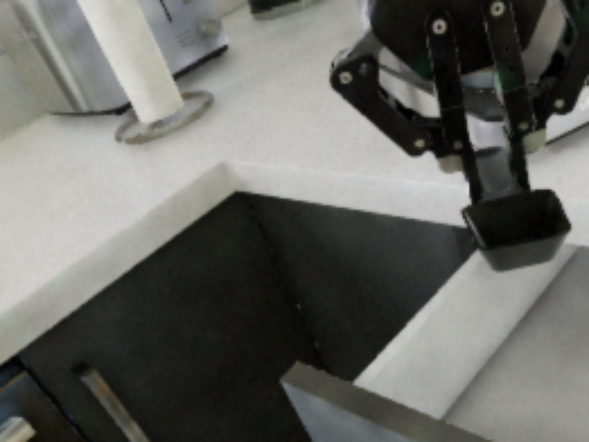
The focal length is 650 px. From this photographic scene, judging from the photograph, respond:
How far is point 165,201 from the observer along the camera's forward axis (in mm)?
661

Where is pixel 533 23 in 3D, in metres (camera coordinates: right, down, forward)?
(0.106, -0.087, 0.290)

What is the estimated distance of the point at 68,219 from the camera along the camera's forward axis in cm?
71.0

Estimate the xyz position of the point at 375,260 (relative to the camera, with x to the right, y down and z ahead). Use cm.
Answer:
(8.1, 4.0, 63.7)

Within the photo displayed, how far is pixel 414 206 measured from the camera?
520 millimetres

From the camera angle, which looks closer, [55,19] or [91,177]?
[91,177]

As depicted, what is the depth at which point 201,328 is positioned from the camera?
72.4 cm

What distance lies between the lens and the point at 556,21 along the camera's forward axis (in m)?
0.446

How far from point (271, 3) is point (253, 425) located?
29.53 inches

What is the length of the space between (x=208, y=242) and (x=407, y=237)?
237 millimetres

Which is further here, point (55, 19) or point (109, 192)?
point (55, 19)

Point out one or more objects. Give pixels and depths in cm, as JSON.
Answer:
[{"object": "black utensil", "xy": [531, 222], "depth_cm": 31.0}]

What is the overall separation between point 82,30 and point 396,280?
580mm

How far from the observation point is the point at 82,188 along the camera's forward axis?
2.572 ft

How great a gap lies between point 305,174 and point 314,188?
0.048 feet

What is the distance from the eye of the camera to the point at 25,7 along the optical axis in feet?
3.184

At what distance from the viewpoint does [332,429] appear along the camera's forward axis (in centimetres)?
40.9
